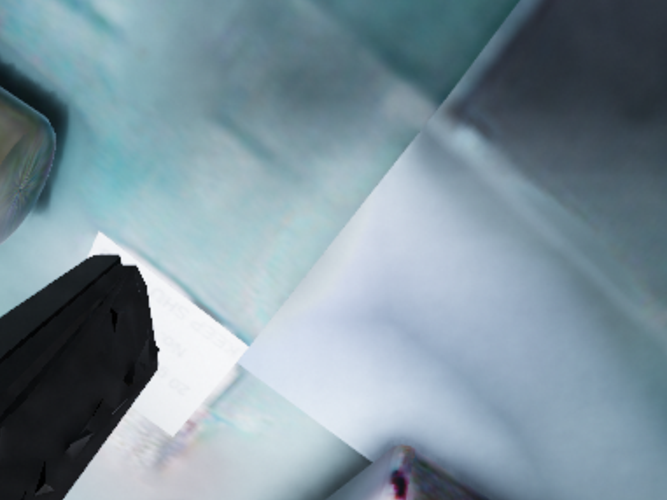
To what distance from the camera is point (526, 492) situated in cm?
17.7

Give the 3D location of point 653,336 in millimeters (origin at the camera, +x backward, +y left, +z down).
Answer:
(-144, -82, 22)

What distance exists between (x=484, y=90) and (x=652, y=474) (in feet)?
0.399

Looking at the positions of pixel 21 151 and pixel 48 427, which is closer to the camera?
pixel 48 427

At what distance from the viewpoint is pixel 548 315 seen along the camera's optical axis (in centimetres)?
14.9

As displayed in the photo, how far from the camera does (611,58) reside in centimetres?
12.0

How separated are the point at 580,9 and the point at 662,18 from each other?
1.6 cm

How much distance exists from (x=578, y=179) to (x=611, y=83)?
22mm

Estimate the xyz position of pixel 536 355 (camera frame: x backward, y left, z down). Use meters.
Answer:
(-0.155, -0.055, 0.028)

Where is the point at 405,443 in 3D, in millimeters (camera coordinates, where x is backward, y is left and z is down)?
(-180, -22, 59)

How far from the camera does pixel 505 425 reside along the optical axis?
16.8 centimetres

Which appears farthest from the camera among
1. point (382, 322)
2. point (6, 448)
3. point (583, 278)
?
point (382, 322)

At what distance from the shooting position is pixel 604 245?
137 millimetres

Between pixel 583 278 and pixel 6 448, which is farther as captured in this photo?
pixel 583 278

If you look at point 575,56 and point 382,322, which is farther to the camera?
point 382,322

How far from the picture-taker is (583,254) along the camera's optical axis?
140 mm

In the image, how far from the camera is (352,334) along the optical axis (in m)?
0.167

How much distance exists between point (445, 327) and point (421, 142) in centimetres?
5.1

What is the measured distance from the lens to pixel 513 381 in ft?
0.527

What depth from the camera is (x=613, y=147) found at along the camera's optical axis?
127 millimetres

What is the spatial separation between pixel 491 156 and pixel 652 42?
4.0 centimetres

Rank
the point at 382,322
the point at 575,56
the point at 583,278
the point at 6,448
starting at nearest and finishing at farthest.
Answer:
the point at 6,448, the point at 575,56, the point at 583,278, the point at 382,322

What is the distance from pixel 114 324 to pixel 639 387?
138 mm
